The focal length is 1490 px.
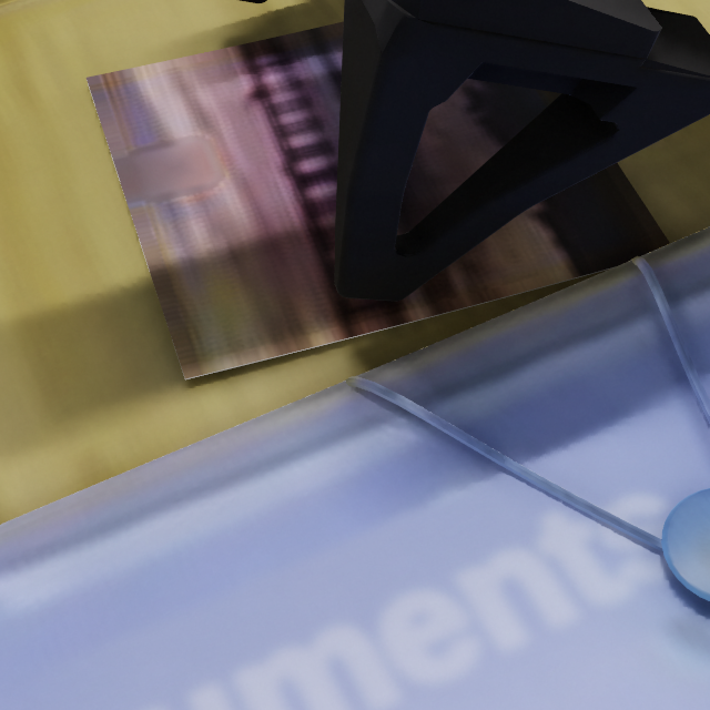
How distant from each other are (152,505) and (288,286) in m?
0.07

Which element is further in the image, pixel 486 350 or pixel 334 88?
pixel 334 88

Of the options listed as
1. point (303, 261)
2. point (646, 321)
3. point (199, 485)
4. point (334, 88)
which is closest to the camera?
point (199, 485)

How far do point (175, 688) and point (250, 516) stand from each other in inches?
1.35

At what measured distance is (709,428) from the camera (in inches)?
10.53

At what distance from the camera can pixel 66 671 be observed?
24.1cm

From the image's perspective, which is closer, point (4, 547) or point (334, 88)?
point (4, 547)

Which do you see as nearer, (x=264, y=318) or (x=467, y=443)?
(x=467, y=443)

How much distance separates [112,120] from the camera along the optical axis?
34.1 cm

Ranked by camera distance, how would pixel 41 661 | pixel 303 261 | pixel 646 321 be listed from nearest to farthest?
pixel 41 661
pixel 646 321
pixel 303 261

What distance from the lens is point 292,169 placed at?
0.33 meters

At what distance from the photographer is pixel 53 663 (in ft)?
0.79

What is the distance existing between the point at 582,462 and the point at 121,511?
0.08 m

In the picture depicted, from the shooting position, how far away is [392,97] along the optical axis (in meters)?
0.23

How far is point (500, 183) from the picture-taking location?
0.27m

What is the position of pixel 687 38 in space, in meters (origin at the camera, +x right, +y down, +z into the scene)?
(0.056, -0.054, 0.253)

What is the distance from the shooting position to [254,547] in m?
0.26

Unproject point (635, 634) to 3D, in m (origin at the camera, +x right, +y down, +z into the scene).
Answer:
(0.045, 0.045, 0.242)

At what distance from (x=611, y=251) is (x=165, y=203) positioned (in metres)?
0.10

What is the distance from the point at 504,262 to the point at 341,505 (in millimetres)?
75

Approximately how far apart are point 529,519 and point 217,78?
14.6 cm

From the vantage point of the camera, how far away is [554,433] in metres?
0.27

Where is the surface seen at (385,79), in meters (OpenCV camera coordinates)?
(0.005, -0.042, 0.227)
